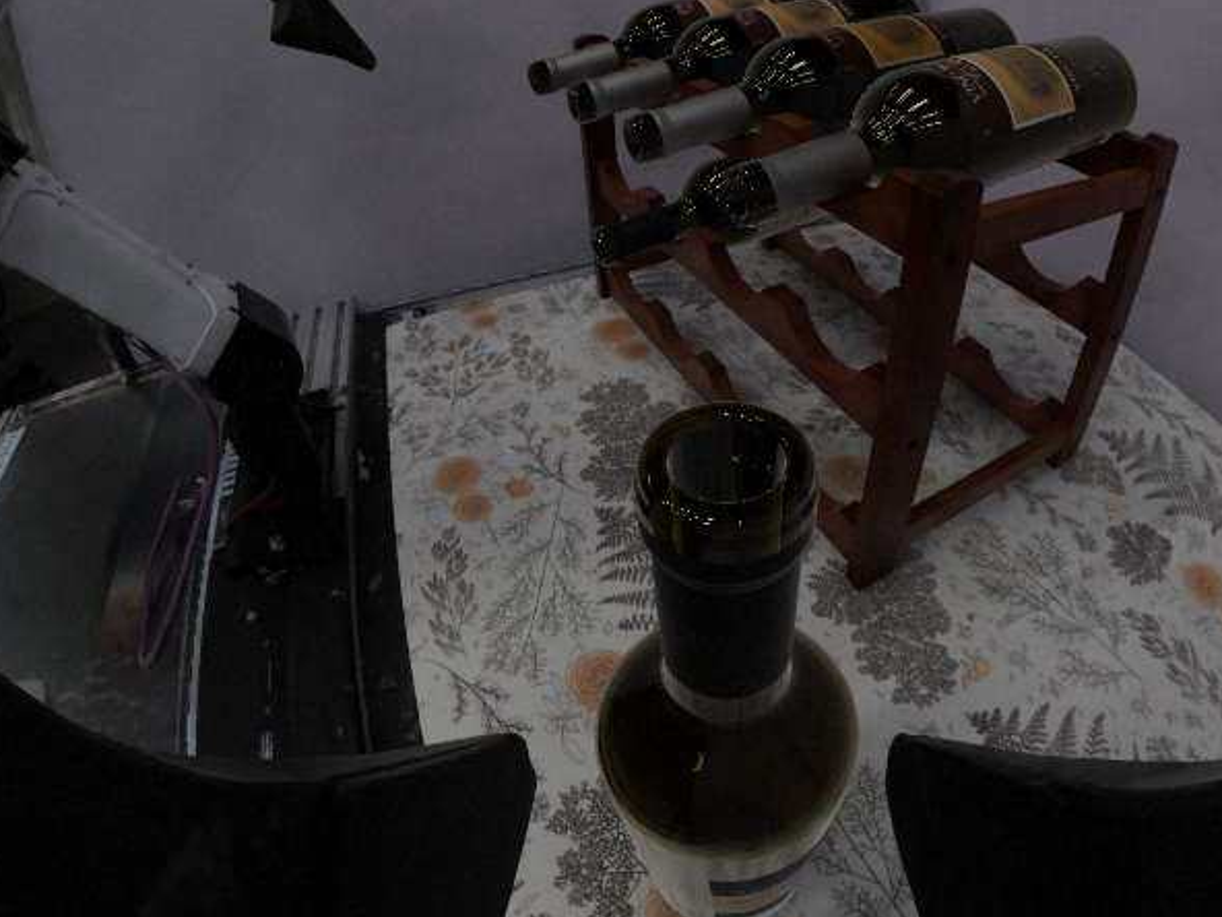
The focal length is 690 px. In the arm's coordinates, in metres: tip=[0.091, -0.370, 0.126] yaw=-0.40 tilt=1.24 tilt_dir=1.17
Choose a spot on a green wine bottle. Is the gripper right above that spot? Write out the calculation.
Green wine bottle: pixel (775, 759)
Spot straight below the gripper: (713, 836)
Offset right in the image ≈ 0.015 m
Offset up in the image ≈ 0.015 m
Image right, in the arm's axes = (cos(yaw), sin(yaw)) = (cos(-0.40), sin(-0.40)) = (0.921, -0.389)
Image up, in the arm's axes = (-sin(yaw), cos(yaw)) = (0.389, 0.921)
Move = offset right · image right + offset up · image up = 0.015 · (0.921, -0.389) + 0.015 · (0.389, 0.921) = (0.020, 0.008) m
New position = tip + move = (0.091, -0.370) + (0.020, 0.008) = (0.111, -0.362) m
Length of the move = √(0.020² + 0.008²) = 0.022 m
Lined up (within 0.02 m)? 0.022 ≥ 0.02, so no
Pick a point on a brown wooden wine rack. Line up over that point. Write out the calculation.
Brown wooden wine rack: pixel (1136, 174)
Spot straight below the gripper: (713, 836)
Offset right in the image ≈ 0.253 m
Offset up in the image ≈ 0.302 m
Image right, in the arm's axes = (cos(yaw), sin(yaw)) = (cos(-0.40), sin(-0.40)) = (0.921, -0.389)
Image up, in the arm's axes = (-sin(yaw), cos(yaw)) = (0.389, 0.921)
Move = offset right · image right + offset up · image up = 0.253 · (0.921, -0.389) + 0.302 · (0.389, 0.921) = (0.350, 0.180) m
New position = tip + move = (0.091, -0.370) + (0.350, 0.180) = (0.441, -0.190) m
Length of the move = √(0.350² + 0.180²) = 0.394 m
Lined up before moving (within 0.02 m)? 0.394 ≥ 0.02, so no
